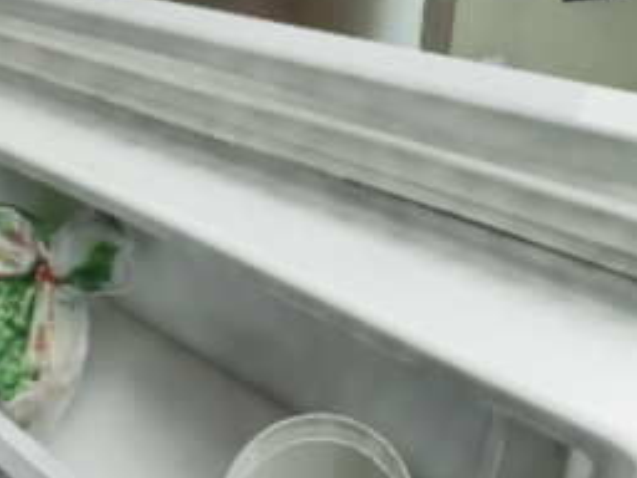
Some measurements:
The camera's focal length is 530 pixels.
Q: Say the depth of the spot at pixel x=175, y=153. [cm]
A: 26.1
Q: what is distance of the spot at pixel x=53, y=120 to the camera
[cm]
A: 29.3
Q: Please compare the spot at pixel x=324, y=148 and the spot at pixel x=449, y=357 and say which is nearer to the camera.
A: spot at pixel x=449, y=357
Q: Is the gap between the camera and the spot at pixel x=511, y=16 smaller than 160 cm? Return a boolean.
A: True
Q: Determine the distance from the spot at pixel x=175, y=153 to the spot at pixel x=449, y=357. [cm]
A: 16.2
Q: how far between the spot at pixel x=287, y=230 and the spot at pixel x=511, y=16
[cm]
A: 99.4
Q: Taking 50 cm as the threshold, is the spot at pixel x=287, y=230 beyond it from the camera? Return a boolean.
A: False
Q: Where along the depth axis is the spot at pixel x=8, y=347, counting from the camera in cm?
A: 30.2
